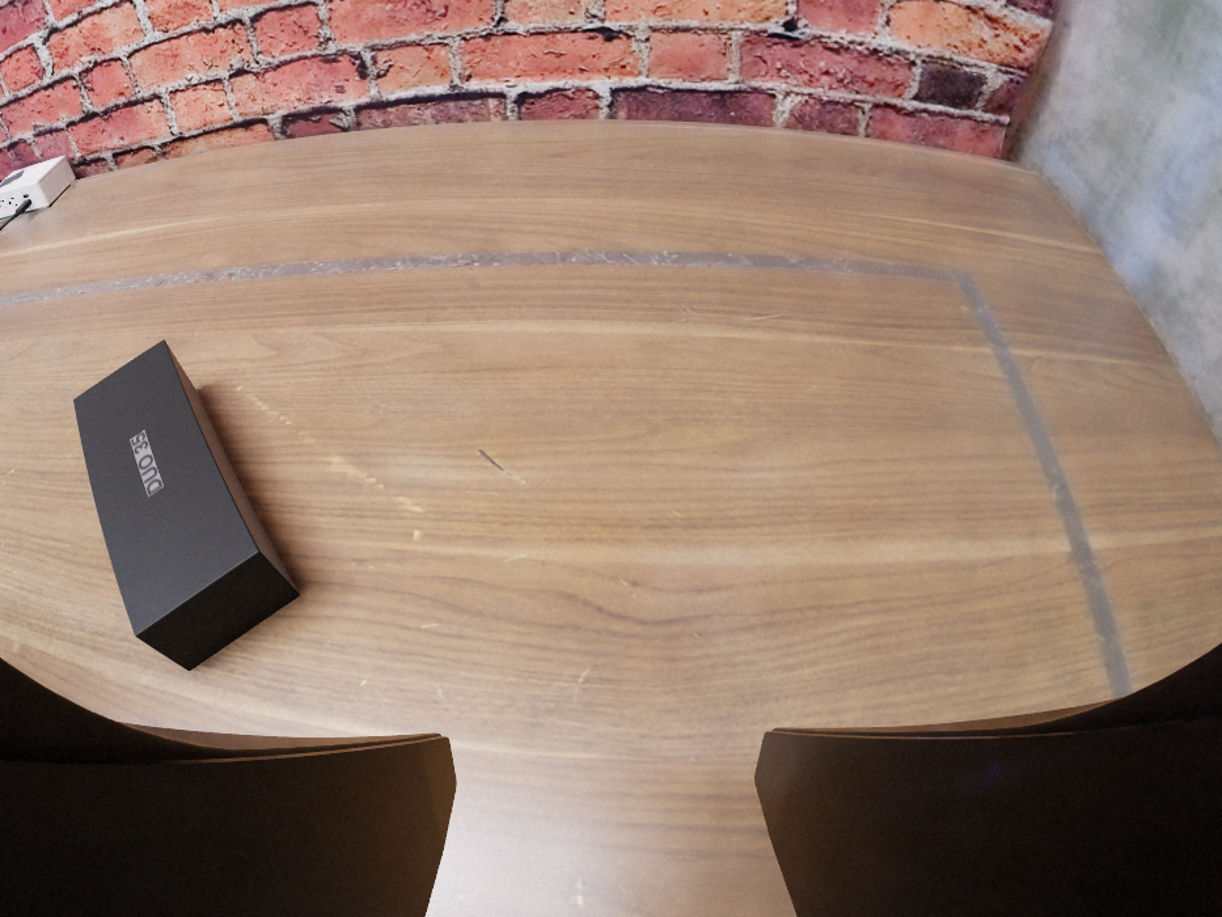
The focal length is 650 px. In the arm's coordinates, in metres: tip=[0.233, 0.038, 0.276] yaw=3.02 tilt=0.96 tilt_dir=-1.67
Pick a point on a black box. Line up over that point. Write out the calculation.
Black box: at (174, 514)
Spot straight below the gripper: (602, 823)
Gap right in the picture ≈ -0.227 m
Gap up in the picture ≈ 0.130 m
Picture right, in the arm's axes = (cos(yaw), sin(yaw)) = (cos(3.02), sin(3.02)) = (-0.993, 0.121)
Picture up, in the arm's axes = (-sin(yaw), cos(yaw)) = (-0.121, -0.993)
Move = gap right · picture right + gap up · picture up = -0.227 · (-0.993, 0.121) + 0.130 · (-0.121, -0.993) = (0.210, -0.157) m
Target = tip + move = (0.233, 0.038) + (0.210, -0.157) = (0.443, -0.119) m
Distance to move = √(0.210² + (-0.157)²) = 0.262 m
Lined up before the move (within 0.02 m)? 0.262 ≥ 0.02, so no
